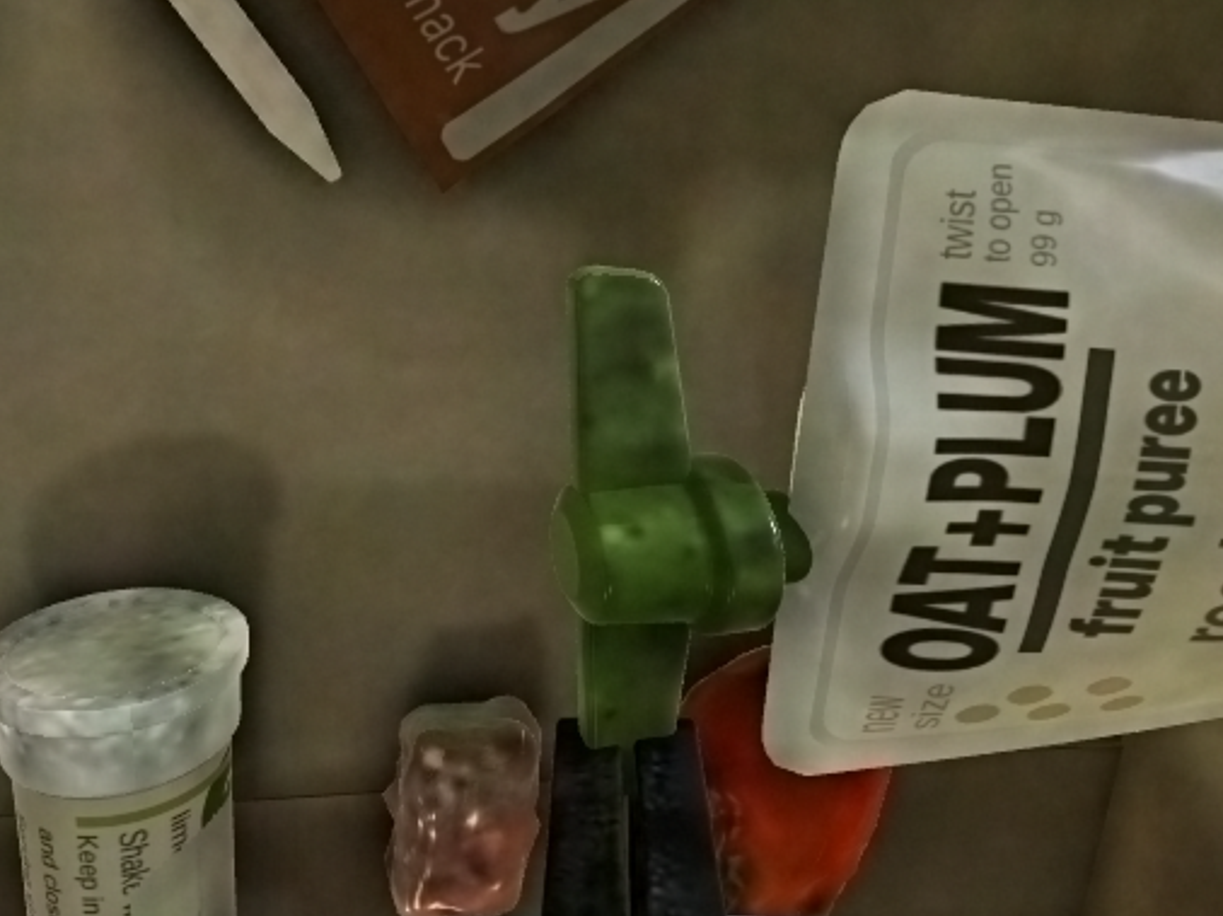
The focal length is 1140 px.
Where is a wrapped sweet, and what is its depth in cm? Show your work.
Position in the image: (458, 861)
Edges: (392, 812), (536, 812)
Size in pixels = 536 - 392 = 144 px
Real size: about 2.3 cm
Depth = focal length * real size / size in pixels = 1140 * 2.3 / 144 = 18.2 cm
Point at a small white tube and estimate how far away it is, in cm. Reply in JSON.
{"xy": [143, 740], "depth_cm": 14.5}
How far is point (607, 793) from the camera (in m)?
0.11
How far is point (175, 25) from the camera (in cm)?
15.0
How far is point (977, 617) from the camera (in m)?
0.12
